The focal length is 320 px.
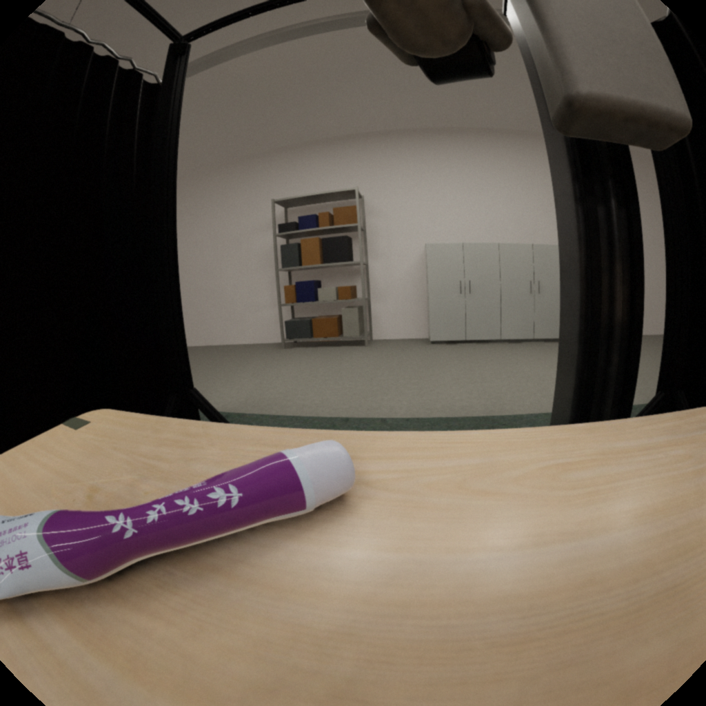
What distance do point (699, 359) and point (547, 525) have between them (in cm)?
175.8

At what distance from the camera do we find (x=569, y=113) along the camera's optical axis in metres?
0.206

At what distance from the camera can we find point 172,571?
91 mm

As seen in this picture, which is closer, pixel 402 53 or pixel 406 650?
pixel 406 650

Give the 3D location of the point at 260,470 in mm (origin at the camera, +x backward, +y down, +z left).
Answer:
(-117, 46, 36)

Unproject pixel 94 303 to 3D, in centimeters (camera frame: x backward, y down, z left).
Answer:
(-106.8, -21.6, 111.8)

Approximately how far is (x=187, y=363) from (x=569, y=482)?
135.4 cm

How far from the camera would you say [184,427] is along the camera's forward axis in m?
0.230

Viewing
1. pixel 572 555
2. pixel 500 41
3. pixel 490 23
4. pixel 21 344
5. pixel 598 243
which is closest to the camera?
pixel 572 555

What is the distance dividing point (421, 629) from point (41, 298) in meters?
1.425

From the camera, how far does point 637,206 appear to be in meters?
0.263

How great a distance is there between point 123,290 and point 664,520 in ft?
5.670

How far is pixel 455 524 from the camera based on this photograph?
118 millimetres

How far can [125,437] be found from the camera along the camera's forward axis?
0.207 m

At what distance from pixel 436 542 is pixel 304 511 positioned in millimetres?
56

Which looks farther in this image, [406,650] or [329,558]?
[329,558]

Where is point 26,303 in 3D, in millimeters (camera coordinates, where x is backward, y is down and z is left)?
(-729, -179, 1184)

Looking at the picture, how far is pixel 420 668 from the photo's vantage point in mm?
57

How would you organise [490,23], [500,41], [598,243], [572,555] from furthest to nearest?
[598,243], [500,41], [490,23], [572,555]

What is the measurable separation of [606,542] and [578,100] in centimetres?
34.8

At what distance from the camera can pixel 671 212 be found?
691 millimetres

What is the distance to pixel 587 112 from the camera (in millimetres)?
188

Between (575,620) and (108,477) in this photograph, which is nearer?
(575,620)
